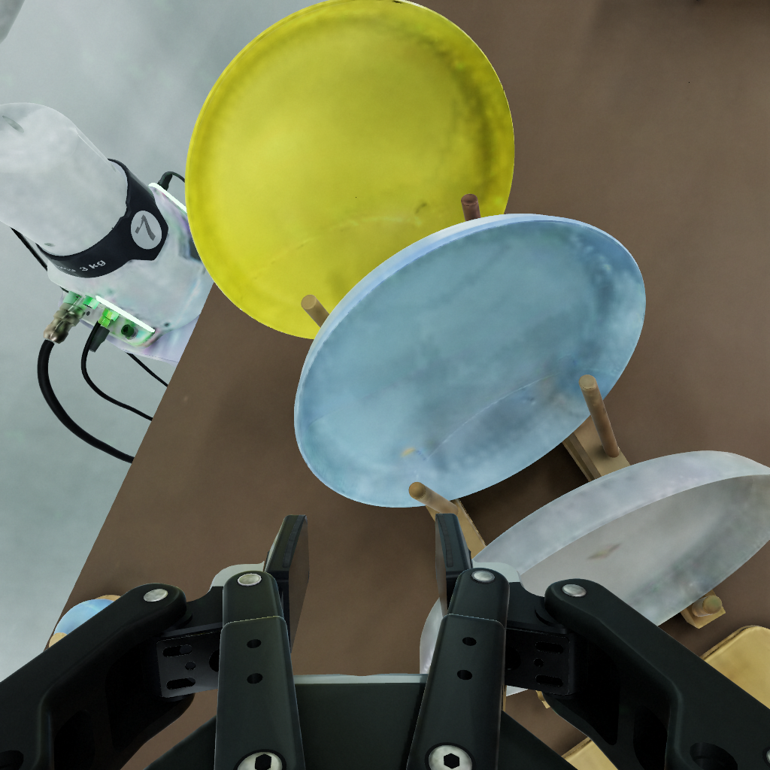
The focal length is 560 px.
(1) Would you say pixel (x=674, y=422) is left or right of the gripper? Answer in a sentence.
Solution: Horizontally, pixel (x=674, y=422) is offset from the gripper to the right.
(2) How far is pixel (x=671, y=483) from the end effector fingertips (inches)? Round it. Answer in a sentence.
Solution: From the fingertips, the distance to pixel (x=671, y=483) comes to 4 in.
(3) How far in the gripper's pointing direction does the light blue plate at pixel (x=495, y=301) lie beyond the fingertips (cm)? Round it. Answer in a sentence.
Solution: Along where the gripper points, the separation between its tips and the light blue plate at pixel (x=495, y=301) is 10 cm.
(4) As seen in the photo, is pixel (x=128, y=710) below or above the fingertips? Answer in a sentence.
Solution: In the photo, pixel (x=128, y=710) is below the fingertips.
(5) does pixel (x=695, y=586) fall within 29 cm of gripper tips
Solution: yep
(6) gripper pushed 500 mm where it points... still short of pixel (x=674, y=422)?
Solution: nope
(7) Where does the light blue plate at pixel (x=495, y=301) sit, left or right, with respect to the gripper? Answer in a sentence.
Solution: With the gripper as reference, the light blue plate at pixel (x=495, y=301) sits to the right.
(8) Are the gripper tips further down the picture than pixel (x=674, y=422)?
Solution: Yep.
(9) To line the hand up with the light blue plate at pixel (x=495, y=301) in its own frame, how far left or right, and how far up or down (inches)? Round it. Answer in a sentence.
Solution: In the gripper frame, pointing the fingers straight at the light blue plate at pixel (x=495, y=301) calls for a shift of 2 in to the right and 3 in up.
